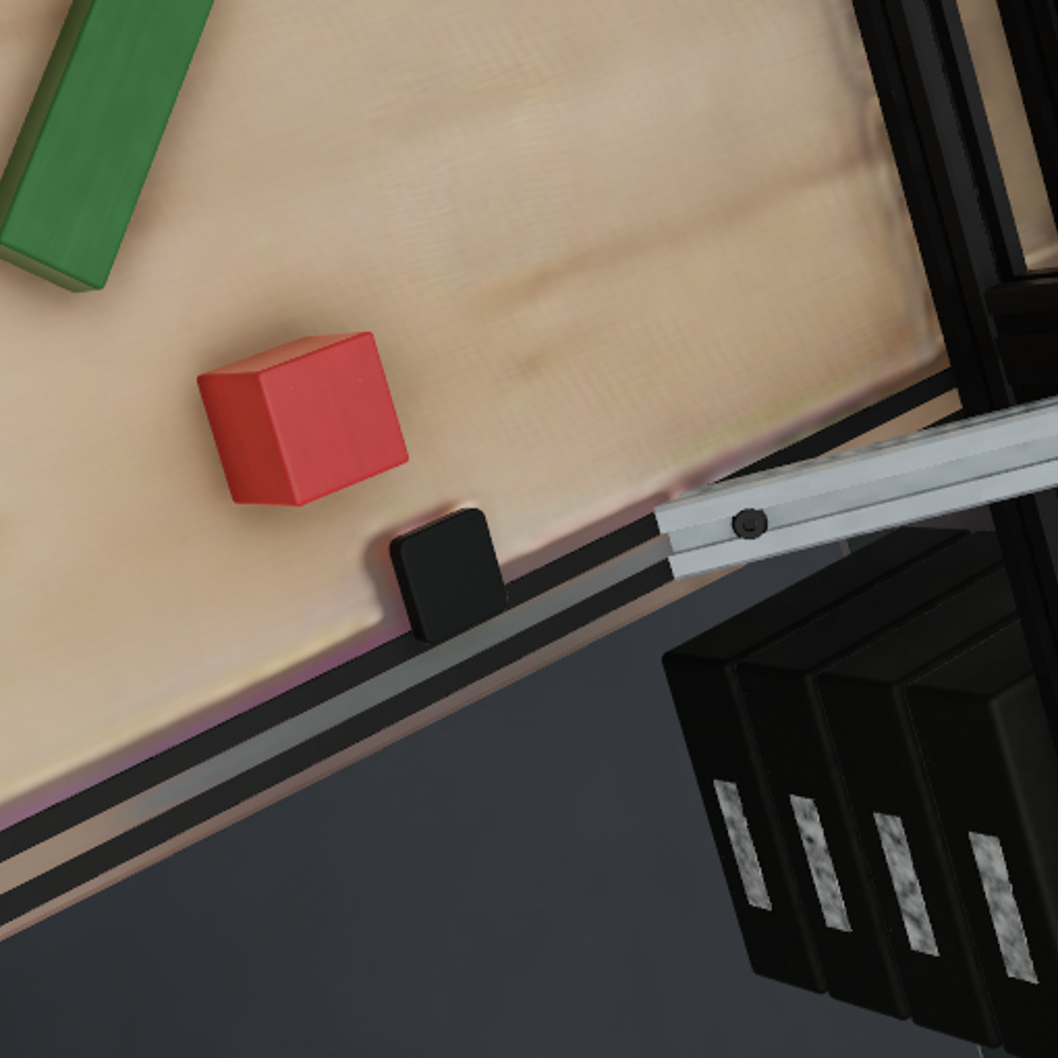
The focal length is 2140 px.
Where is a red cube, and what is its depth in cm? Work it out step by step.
Pixel: (283, 440)
Edges: (216, 447), (391, 394)
Span in pixels = √((391 − 216)² + (447 − 394)²) = 183 px
Real span ≈ 4.1 cm
Depth = focal length × real span / span in pixels = 2140 × 4.1 / 183 = 47.9 cm
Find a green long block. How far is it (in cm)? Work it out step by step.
Pixel: (79, 212)
Edges: (40, 80), (164, 130)
Span in pixels = √((164 − 40)² + (130 − 80)²) = 134 px
Real span ≈ 2.8 cm
Depth = focal length × real span / span in pixels = 2140 × 2.8 / 134 = 44.7 cm
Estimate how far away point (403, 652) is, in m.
0.496
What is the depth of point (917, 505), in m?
0.524
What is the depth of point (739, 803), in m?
0.712
